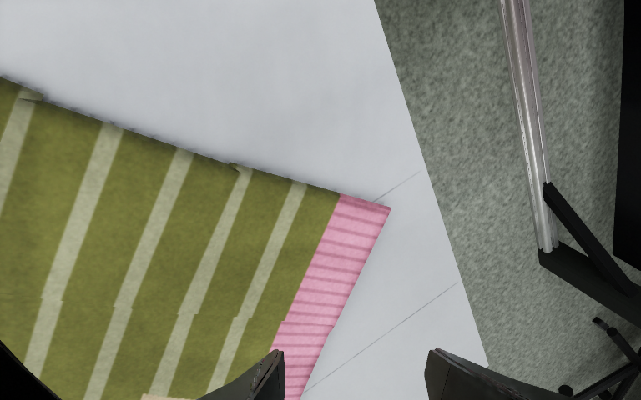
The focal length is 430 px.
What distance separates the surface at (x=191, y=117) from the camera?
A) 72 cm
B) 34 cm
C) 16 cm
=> C
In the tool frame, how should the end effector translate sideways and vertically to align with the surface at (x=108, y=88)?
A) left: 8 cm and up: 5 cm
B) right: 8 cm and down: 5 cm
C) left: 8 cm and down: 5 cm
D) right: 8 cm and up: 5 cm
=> A
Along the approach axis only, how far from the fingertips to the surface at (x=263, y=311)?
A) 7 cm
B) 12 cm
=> A
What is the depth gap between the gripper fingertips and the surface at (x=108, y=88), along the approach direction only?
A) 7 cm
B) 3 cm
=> A
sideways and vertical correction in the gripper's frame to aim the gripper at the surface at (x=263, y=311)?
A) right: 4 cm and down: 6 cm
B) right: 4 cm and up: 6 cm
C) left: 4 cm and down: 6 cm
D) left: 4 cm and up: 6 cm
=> C
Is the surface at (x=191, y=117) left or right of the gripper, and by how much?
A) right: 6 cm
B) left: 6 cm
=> B
